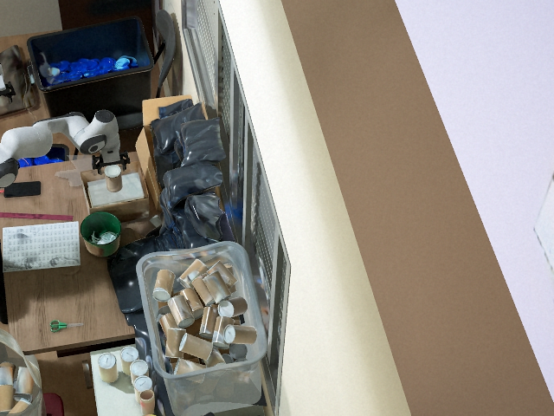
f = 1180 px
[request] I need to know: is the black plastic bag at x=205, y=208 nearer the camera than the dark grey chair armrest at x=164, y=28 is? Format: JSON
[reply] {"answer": true}
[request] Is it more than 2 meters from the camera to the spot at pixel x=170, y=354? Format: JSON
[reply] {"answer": true}
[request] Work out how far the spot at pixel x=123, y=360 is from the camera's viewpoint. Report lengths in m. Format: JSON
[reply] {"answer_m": 4.32}
